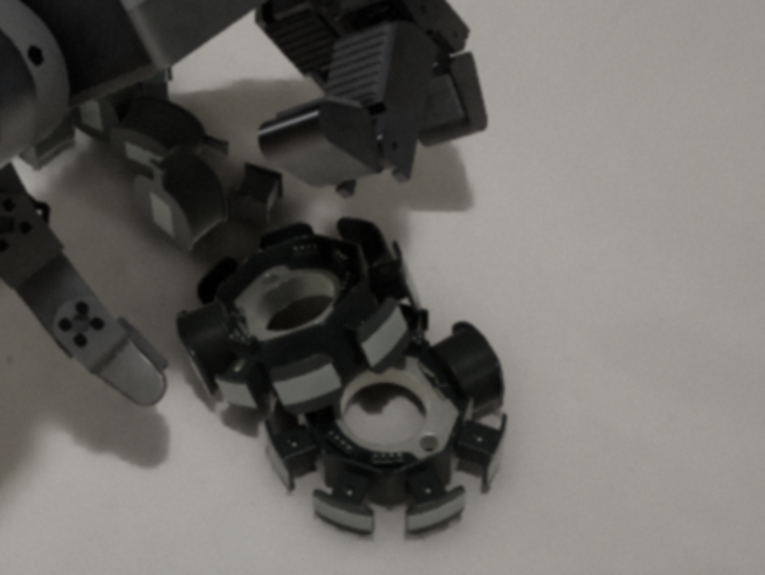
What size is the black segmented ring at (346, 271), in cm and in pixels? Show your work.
Physical size ~ 8.3 cm
Edge pixels: (197, 375), (405, 259)
Apparent size = sqrt((405 - 197)**2 + (375 - 259)**2) = 238 px
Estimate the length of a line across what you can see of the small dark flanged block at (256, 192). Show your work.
Physical size ~ 2.1 cm
Edge pixels: (248, 218), (265, 168)
Apparent size = sqrt((265 - 248)**2 + (218 - 168)**2) = 53 px
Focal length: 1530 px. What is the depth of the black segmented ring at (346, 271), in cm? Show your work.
Distance = focal length * physical size / apparent size = 1530 * 8.3 / 238 = 53.4 cm
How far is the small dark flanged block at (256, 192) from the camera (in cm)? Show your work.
Distance = focal length * physical size / apparent size = 1530 * 2.1 / 53 = 60.6 cm
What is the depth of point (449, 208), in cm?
60.8
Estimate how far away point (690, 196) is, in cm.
60.6
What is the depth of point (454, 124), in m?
0.538
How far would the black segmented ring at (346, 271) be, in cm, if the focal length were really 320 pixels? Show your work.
Distance = focal length * physical size / apparent size = 320 * 8.3 / 238 = 11.2 cm
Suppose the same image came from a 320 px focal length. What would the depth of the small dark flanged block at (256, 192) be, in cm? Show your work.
Distance = focal length * physical size / apparent size = 320 * 2.1 / 53 = 12.7 cm
